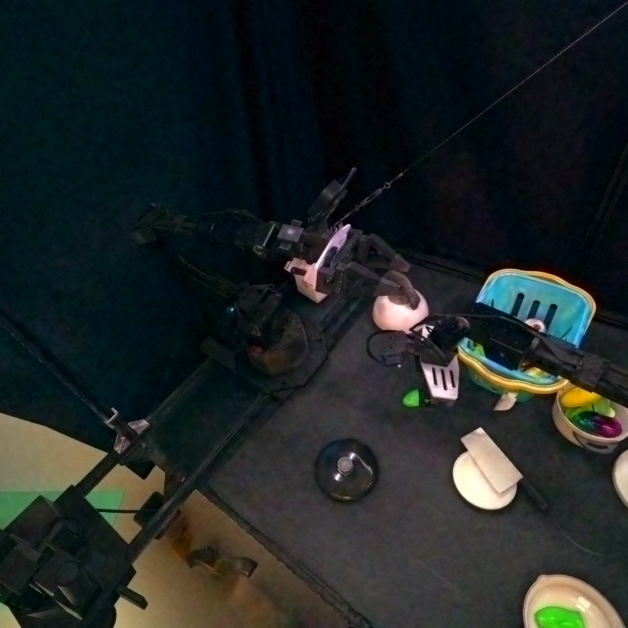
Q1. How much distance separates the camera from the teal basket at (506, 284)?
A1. The teal basket at (506, 284) sits 82.8 centimetres from the camera.

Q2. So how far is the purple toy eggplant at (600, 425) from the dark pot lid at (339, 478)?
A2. The distance of the purple toy eggplant at (600, 425) from the dark pot lid at (339, 478) is about 43.5 centimetres.

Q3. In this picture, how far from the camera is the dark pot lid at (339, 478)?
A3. The distance from the camera to the dark pot lid at (339, 478) is 70.5 centimetres.

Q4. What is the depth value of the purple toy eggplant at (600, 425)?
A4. The photo places the purple toy eggplant at (600, 425) at a depth of 65.5 centimetres.

